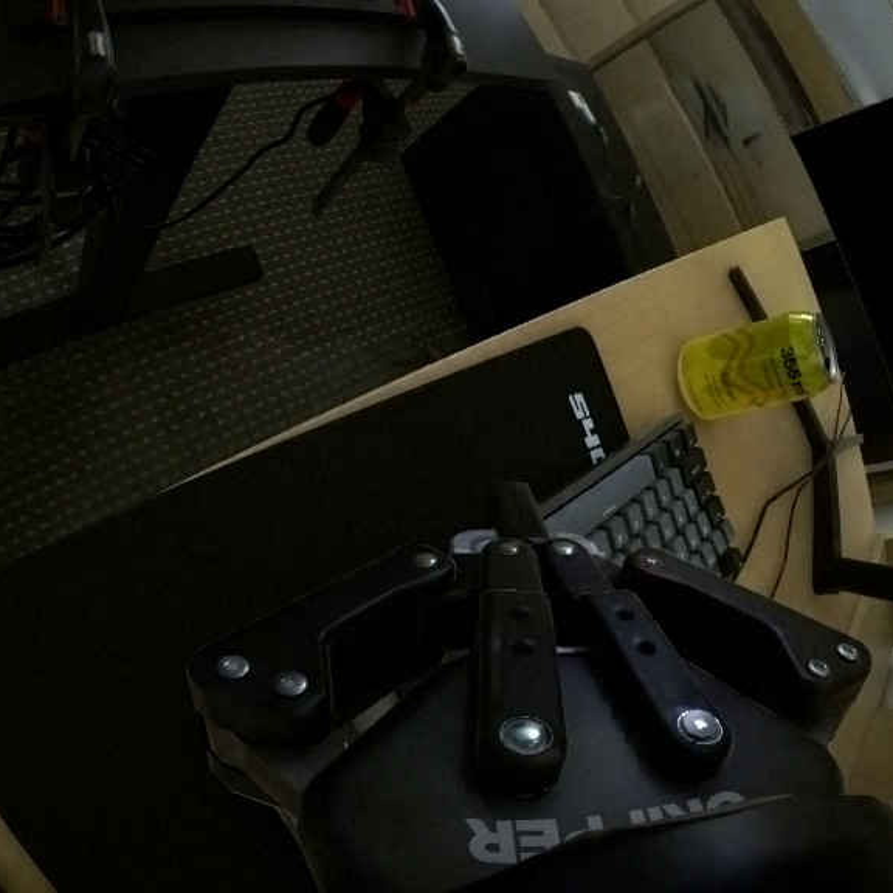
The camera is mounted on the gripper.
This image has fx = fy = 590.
What is the distance between the camera and the yellow drink can at 779,348?
Answer: Approximately 36.2 cm
Up or down relative to the camera picture to get the arm pointing at the yellow drink can at 779,348?
Answer: Up
Is the TCP nearer the point at 194,98 or the point at 379,72?
Answer: The point at 379,72
How far left or right should I steer the arm to line up with the yellow drink can at 779,348?
Answer: Right by 23.2 cm
from the fingertips, is the point at 479,420 under 22 cm away
Answer: Yes
